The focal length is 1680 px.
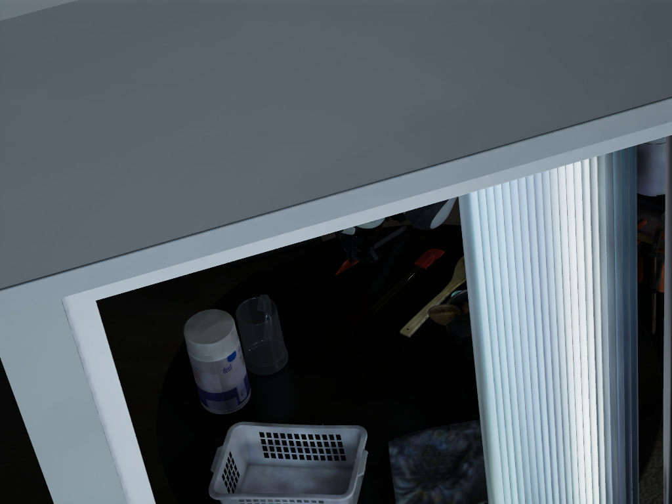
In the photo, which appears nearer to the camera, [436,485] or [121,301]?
[436,485]

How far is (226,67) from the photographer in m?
1.739

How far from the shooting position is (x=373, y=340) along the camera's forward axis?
3.642 meters

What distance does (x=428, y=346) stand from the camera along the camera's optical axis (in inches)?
141.98

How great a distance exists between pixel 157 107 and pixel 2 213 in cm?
20.0

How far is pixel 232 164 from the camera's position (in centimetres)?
182.0

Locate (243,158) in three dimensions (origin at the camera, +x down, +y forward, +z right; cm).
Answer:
(-10.1, 181.9, -10.0)

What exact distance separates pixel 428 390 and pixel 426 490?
29.7cm

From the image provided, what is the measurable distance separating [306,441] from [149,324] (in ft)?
5.005

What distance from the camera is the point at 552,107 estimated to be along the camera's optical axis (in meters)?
1.898

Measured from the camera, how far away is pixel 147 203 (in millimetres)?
1820

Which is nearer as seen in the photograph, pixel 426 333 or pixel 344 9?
pixel 344 9

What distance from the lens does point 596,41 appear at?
1.857 meters

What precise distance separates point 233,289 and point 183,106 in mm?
2082

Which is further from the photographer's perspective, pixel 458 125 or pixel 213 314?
pixel 213 314

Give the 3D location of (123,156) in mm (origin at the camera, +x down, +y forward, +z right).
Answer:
(-101, 1772, -224)

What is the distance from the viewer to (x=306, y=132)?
1822 millimetres
